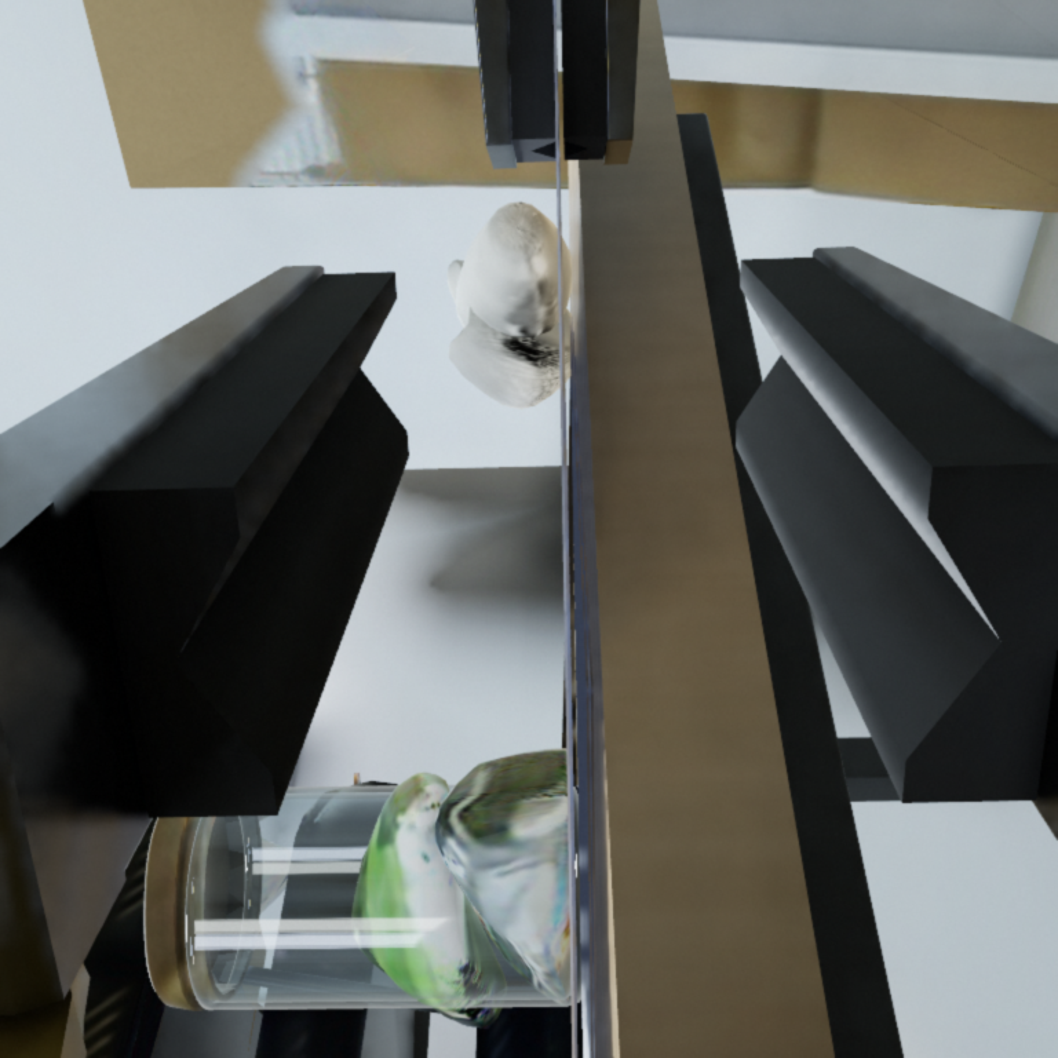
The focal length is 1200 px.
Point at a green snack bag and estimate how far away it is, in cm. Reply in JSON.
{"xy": [420, 794], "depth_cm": 54.3}
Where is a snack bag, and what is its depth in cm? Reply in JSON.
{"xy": [477, 799], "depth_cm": 54.0}
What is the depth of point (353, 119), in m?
1.658
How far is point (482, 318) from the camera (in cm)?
47.7
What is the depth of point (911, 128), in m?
1.566
